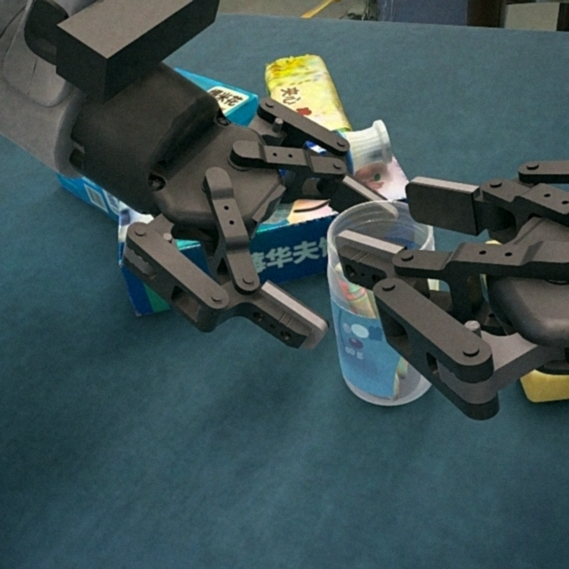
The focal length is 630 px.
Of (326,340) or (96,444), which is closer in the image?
(96,444)

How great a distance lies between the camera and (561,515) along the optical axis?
307 millimetres

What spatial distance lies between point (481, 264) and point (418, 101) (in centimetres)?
44.6

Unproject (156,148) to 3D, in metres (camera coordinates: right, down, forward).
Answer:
(-0.062, -0.066, 0.303)

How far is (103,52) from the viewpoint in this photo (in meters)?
0.253

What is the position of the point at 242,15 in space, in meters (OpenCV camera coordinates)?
(-0.059, -0.376, 0.876)

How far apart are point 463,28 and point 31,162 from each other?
0.511 metres

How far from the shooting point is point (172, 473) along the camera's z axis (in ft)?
1.178

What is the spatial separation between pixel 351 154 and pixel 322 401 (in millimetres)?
172

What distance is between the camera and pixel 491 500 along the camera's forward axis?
0.318 meters

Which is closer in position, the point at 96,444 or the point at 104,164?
the point at 104,164

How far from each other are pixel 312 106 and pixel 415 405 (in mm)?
296

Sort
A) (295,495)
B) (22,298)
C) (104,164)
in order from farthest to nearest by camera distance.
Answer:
1. (22,298)
2. (295,495)
3. (104,164)

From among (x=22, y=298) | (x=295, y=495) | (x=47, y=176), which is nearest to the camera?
(x=295, y=495)

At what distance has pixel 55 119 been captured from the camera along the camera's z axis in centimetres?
30.3

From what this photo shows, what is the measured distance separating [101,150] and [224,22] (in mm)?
631

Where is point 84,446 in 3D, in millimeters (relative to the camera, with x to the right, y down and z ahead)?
(-122, 99, 383)

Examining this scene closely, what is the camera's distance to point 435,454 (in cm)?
34.2

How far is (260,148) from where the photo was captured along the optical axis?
1.102ft

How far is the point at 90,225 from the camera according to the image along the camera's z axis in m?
0.556

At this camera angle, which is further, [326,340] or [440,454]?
[326,340]

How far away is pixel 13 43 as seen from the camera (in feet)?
0.948

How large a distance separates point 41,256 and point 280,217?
0.228 metres
